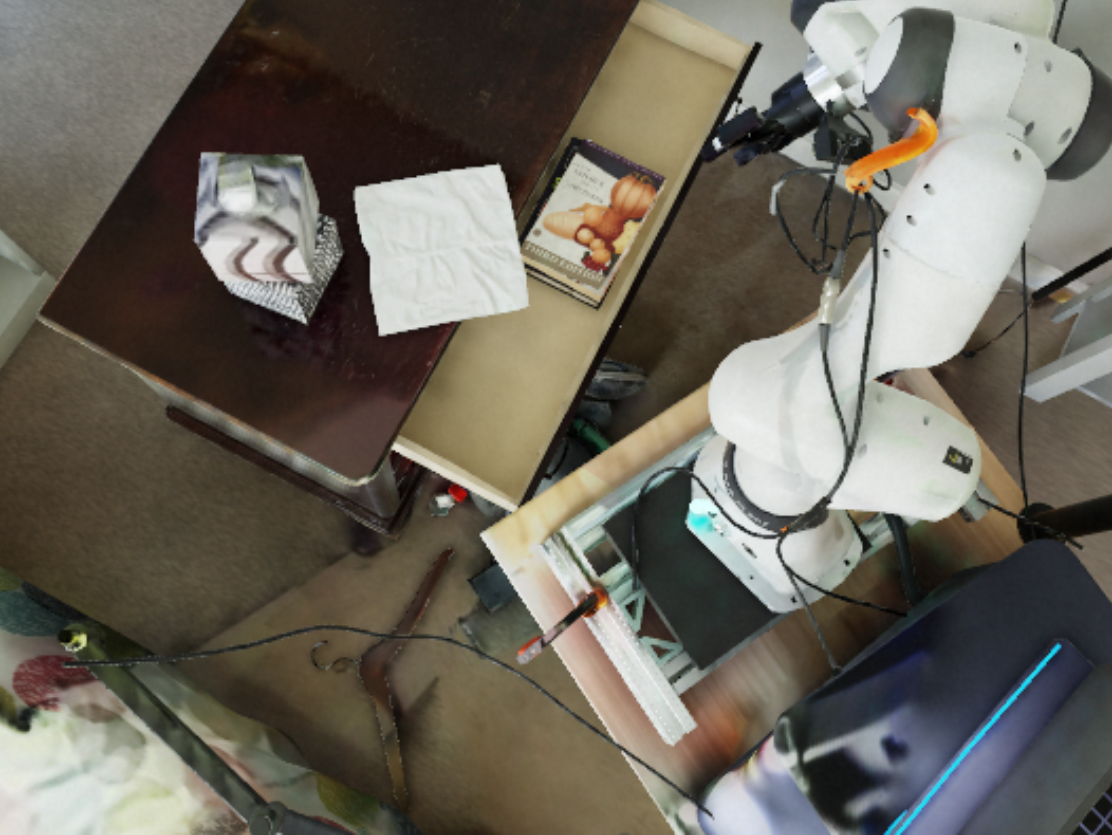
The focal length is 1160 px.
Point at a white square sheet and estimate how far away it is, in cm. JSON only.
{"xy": [447, 256], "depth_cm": 154.2}
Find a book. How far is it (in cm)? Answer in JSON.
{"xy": [571, 237], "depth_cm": 162.7}
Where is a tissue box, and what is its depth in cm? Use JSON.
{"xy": [254, 231], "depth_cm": 127.1}
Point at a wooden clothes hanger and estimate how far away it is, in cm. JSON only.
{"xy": [375, 671], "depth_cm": 213.8}
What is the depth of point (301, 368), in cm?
149.5
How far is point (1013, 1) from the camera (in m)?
1.024
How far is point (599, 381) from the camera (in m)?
2.231
